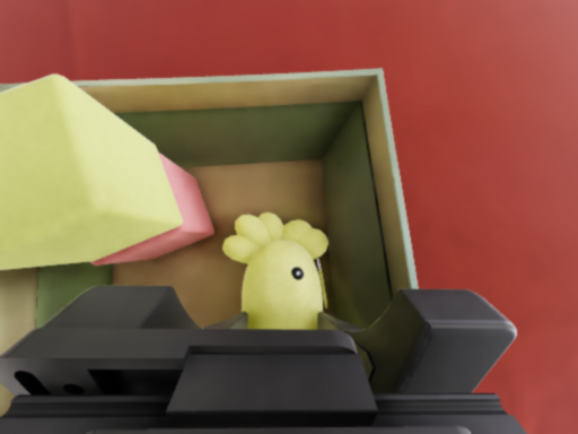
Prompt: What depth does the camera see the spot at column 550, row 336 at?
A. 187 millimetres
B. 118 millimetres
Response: A

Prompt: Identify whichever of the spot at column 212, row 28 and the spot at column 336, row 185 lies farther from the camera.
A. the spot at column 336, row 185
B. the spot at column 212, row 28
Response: B

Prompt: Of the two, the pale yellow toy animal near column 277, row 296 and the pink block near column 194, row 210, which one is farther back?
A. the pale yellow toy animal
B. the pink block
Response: B

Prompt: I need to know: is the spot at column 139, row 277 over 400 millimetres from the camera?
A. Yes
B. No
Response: B

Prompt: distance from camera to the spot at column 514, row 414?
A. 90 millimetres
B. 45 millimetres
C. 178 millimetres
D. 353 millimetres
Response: C

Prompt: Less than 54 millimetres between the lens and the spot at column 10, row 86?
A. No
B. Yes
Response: A

